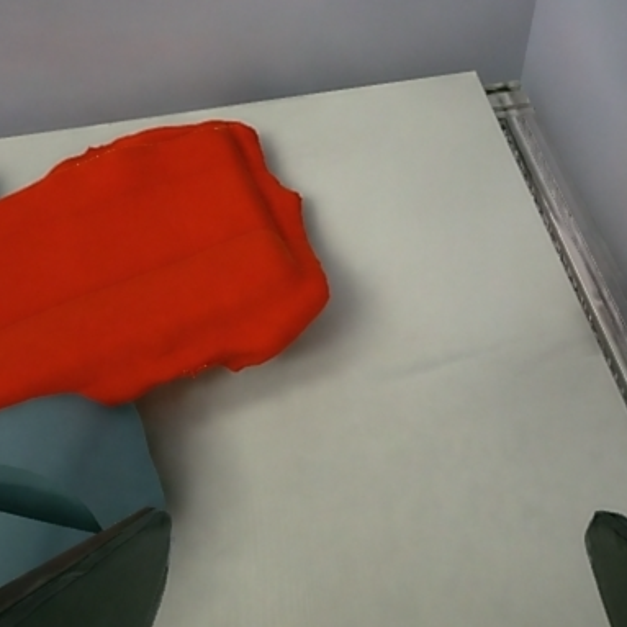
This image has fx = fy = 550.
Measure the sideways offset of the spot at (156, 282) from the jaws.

left by 6.2 inches

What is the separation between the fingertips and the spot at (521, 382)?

about 12.3 inches

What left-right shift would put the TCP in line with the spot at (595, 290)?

right by 7.1 inches

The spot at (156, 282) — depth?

about 15.1 inches

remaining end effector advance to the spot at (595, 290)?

about 12.1 inches

